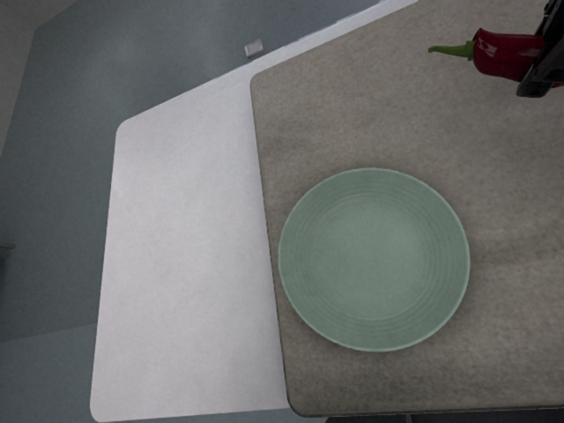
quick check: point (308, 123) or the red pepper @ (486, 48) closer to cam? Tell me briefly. Closer: the red pepper @ (486, 48)
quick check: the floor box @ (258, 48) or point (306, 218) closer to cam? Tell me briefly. Closer: point (306, 218)
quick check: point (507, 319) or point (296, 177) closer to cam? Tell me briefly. Closer: point (507, 319)
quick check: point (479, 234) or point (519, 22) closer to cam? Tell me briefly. Closer: point (479, 234)
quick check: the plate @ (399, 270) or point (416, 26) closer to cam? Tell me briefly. Closer: the plate @ (399, 270)
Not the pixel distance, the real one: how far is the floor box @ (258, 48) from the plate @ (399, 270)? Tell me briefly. Close to 1.704 meters.
